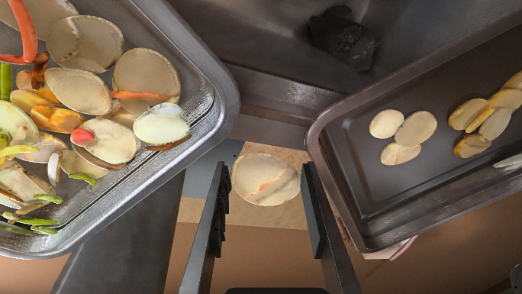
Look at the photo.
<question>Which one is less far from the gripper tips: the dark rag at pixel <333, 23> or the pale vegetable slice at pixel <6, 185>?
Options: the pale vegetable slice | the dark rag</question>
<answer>the pale vegetable slice</answer>
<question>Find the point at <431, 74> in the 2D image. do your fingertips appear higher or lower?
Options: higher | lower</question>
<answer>lower</answer>
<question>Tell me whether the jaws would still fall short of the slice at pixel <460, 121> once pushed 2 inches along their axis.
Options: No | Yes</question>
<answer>Yes</answer>
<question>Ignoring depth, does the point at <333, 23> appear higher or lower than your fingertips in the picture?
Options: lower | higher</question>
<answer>higher</answer>
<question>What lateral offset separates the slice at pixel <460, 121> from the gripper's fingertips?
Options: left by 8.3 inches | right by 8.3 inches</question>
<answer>right by 8.3 inches</answer>
